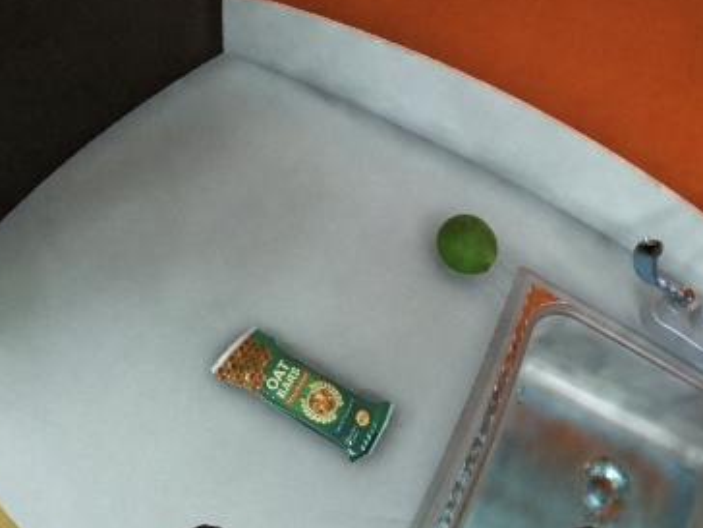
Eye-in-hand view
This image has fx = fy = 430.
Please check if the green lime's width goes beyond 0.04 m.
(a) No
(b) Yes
(b) Yes
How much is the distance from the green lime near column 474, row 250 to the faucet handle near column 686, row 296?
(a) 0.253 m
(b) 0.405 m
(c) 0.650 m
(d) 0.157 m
(a) 0.253 m
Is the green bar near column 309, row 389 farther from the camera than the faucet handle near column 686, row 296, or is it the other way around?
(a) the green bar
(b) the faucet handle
(b) the faucet handle
